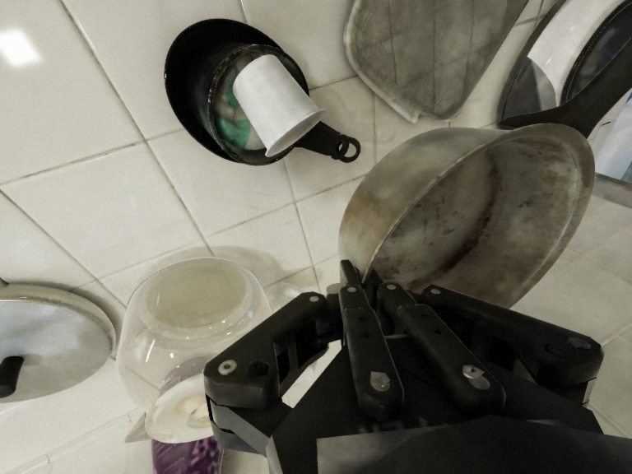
[request] What depth does the camera see the pan at (490, 216) at? [mm]
[reply] 228
[request] How far are the point at (39, 62) and the white small cup at (267, 110) from each other? [mm]
[reply] 162
[request] The pan at (490, 216) from the point at (533, 341), distance? [mm]
[reply] 166
[request] Could you estimate how far the point at (401, 436) is from the camera? [mm]
[reply] 62
[request] The white small cup at (267, 110) — depth? [mm]
[reply] 163
[request] Find the real distance, not the image one, between the point at (601, 365) and the point at (576, 199). [mm]
[reply] 338
[request] Is it the point at (39, 62) or the point at (601, 365) that's farther from the camera?
[reply] point at (601, 365)
